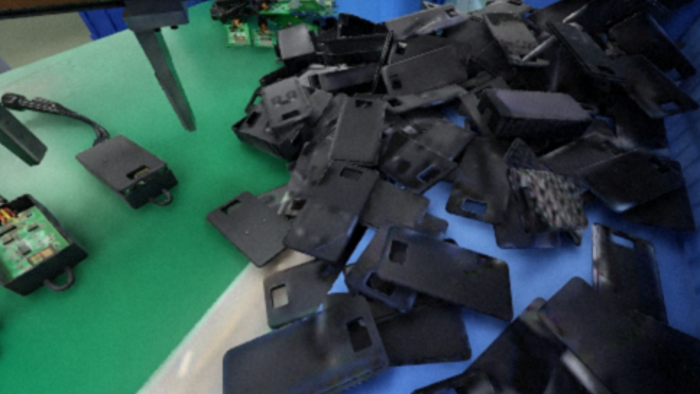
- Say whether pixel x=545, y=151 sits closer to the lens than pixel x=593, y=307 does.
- No.
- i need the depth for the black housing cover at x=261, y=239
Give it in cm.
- About 19.8 cm.
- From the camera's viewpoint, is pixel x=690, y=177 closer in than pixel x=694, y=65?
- Yes.
